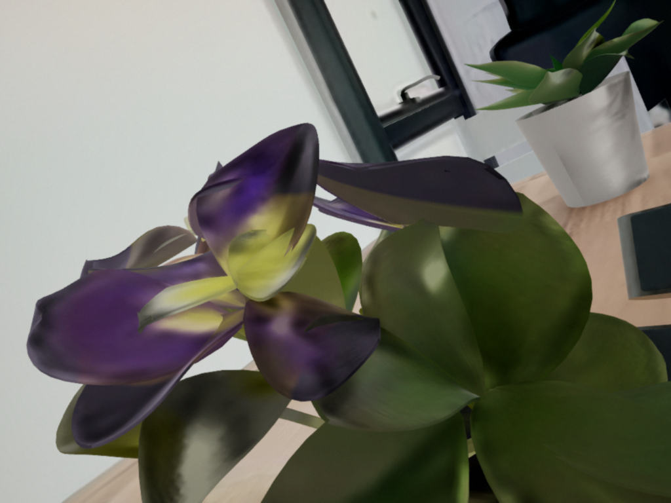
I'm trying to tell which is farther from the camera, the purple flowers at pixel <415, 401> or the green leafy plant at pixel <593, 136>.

The green leafy plant.

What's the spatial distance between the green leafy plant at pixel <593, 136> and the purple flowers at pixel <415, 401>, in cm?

Approximately 49.1 centimeters.

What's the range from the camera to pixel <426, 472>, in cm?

Approximately 7.9 centimeters.

